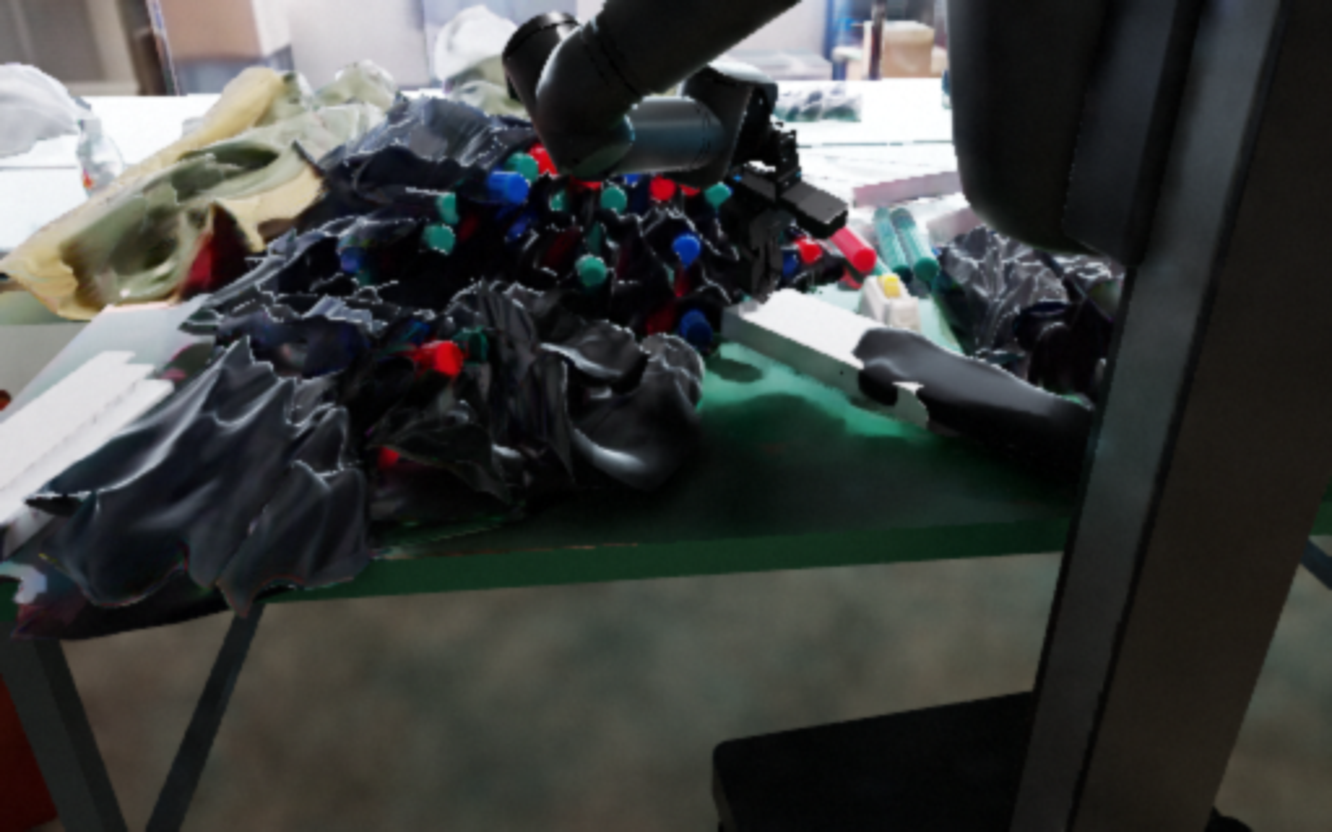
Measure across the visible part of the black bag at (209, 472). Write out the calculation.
Actual size ≈ 25.0 cm
Opposite edges: (72, 579), (292, 408)
Apparent size = √((292 - 72)² + (579 - 408)²) = 279 px
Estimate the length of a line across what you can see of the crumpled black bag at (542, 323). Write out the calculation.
Actual size ≈ 22.1 cm
Opposite edges: (470, 288), (645, 373)
Apparent size = √((645 - 470)² + (373 - 288)²) = 195 px
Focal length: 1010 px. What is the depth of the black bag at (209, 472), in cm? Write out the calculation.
Distance from the camera = focal length × actual size / apparent size = 1010 × 25.0 / 279 = 90.5 cm
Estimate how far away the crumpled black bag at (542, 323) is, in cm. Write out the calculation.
Distance from the camera = focal length × actual size / apparent size = 1010 × 22.1 / 195 = 114.5 cm
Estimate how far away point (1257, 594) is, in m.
0.793
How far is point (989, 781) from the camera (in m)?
1.264
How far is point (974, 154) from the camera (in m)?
0.819
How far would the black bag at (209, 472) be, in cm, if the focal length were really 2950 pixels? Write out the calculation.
Distance from the camera = focal length × actual size / apparent size = 2950 × 25.0 / 279 = 264.3 cm
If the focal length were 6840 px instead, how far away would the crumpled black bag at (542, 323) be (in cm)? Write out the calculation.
Distance from the camera = focal length × actual size / apparent size = 6840 × 22.1 / 195 = 775.2 cm
